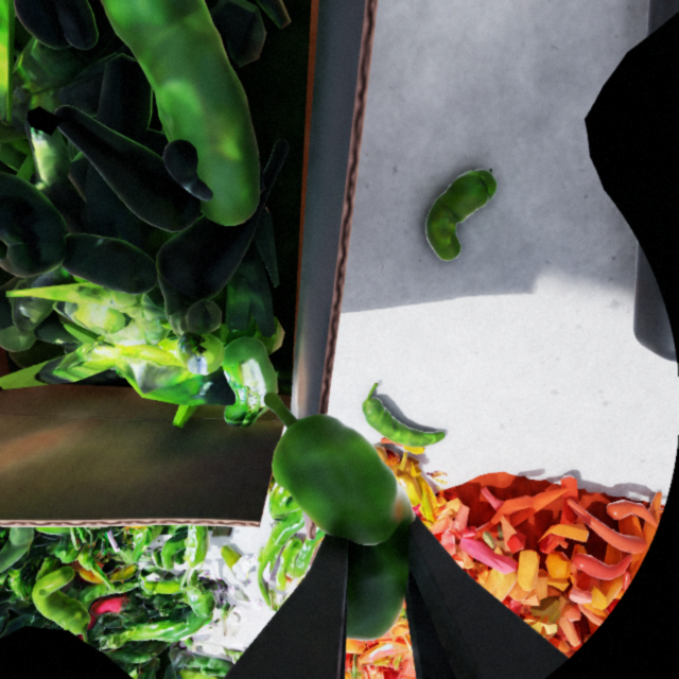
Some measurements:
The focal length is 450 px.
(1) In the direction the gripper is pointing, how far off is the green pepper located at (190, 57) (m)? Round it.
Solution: About 0.07 metres.
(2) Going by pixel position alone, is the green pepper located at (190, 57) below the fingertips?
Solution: No.
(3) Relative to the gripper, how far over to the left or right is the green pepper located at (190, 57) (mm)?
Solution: Left by 59 millimetres.
